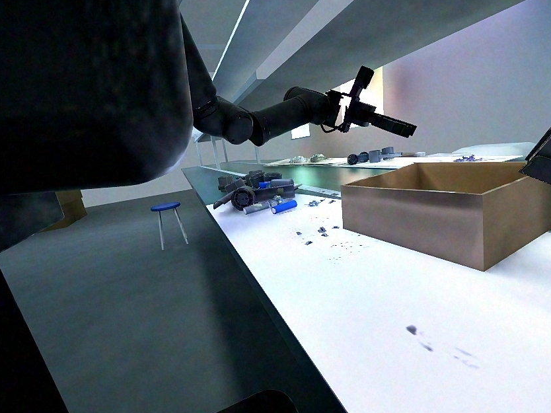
Input: What's the range from the camera to the cardboard box at <474, 199> (inches)? Tell me briefly.
Output: It's 10.0 in away.
Input: What's the depth to the spot at pixel <499, 191> (inches)? Tell me briefly.
Output: 10.2 in from the camera.
Input: At what distance from the camera does the spot at pixel <491, 238> appear (inches)? Tell me briefly.
Output: Maybe 10.1 in.
Input: Need the closer of the spot at pixel <536, 203> and the spot at pixel <137, 23> to the camera. Tell me briefly.
Output: The closer one is the spot at pixel <137, 23>.
Input: Compared with the spot at pixel <545, 338>, is the spot at pixel <319, 204> closer to the camera? True or false?
Output: False.
Input: How far away does the spot at pixel <344, 119> sit from the point where this was shot (inches)? Tell me briefly.
Output: Close to 28.9 in.
